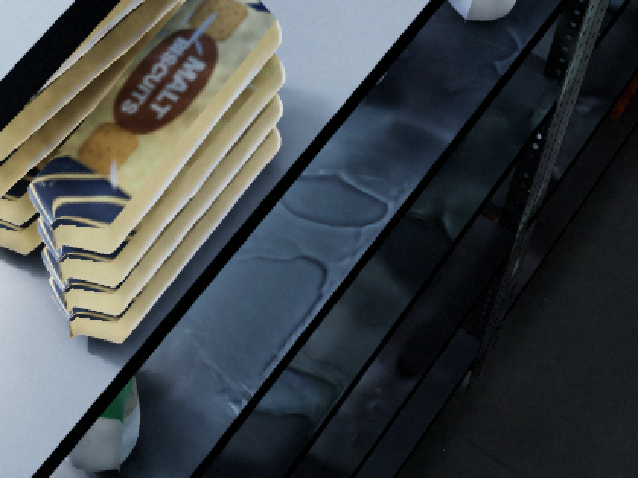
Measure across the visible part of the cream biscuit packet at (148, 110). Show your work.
True size ≈ 6.2 cm
Endpoints: (115, 83), (196, 150)
Apparent size = √((196 - 115)² + (150 - 83)²) = 105 px
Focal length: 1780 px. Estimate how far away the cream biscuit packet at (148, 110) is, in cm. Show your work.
Distance = focal length × true size / apparent size = 1780 × 6.2 / 105 = 105.1 cm
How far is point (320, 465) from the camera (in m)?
2.297
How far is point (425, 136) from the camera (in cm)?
167.0
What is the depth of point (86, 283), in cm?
107.5
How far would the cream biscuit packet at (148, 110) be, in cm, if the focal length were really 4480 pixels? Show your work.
Distance = focal length × true size / apparent size = 4480 × 6.2 / 105 = 264.5 cm
